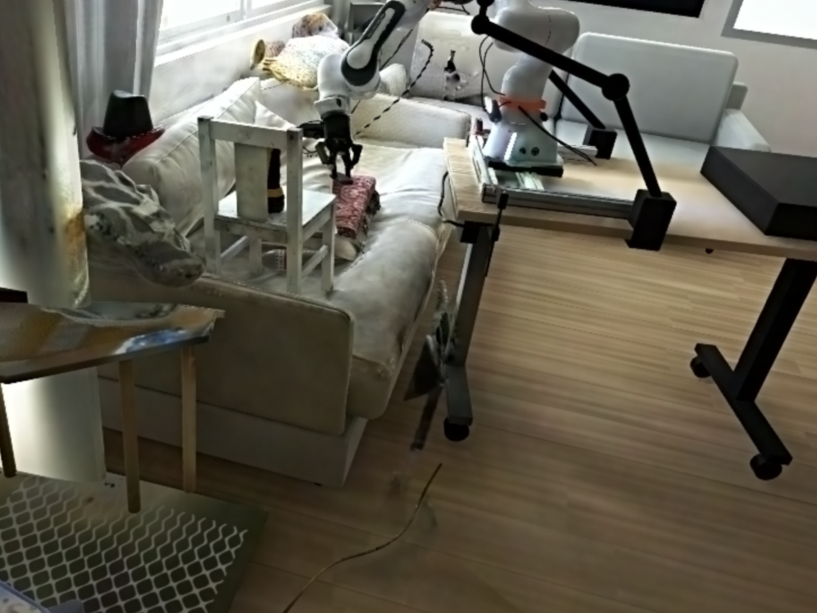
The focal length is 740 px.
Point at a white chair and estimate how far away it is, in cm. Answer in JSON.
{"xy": [238, 212], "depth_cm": 186.2}
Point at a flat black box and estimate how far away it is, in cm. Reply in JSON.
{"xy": [774, 190], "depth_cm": 191.6}
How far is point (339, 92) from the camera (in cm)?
206.4
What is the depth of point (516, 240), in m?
3.599
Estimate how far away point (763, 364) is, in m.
2.307
